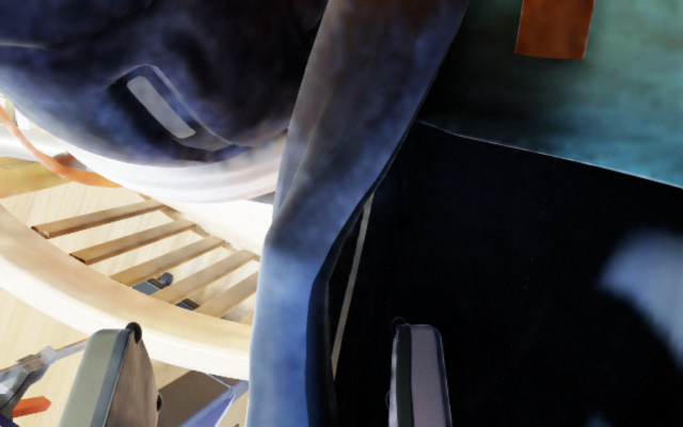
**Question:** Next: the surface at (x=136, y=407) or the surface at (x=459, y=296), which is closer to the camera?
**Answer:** the surface at (x=136, y=407)

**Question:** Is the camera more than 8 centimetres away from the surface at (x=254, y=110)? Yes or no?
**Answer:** yes

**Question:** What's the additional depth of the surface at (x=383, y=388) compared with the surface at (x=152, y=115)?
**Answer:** approx. 5.4 centimetres

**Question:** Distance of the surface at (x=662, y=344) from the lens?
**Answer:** approx. 14.3 centimetres

